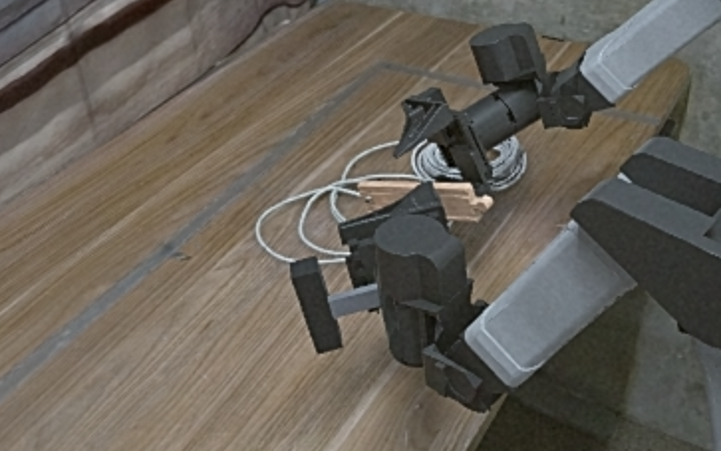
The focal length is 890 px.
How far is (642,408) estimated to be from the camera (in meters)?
1.971

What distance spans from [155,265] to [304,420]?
1.074 feet

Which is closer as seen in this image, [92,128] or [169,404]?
[169,404]

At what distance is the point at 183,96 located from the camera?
1.496m

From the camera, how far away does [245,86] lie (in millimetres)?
1515

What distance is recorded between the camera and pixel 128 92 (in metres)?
1.396

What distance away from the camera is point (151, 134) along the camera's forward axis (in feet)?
4.586

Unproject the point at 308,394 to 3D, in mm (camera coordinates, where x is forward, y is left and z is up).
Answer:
(944, 53, -173)

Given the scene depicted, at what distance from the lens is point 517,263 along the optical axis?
1097mm

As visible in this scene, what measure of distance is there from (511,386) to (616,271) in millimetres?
161

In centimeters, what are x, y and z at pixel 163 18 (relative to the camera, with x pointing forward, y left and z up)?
(141.2, 31.5, 33.1)

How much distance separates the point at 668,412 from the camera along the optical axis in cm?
193.7

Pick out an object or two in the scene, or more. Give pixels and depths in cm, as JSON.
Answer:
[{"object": "flat wooden board", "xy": [451, 193], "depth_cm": 88.6}]

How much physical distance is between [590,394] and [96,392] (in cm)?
134.7

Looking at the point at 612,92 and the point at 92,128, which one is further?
the point at 92,128

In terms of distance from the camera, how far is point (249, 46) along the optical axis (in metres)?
1.653

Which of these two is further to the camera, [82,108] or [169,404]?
[82,108]

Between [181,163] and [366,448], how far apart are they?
1.963ft
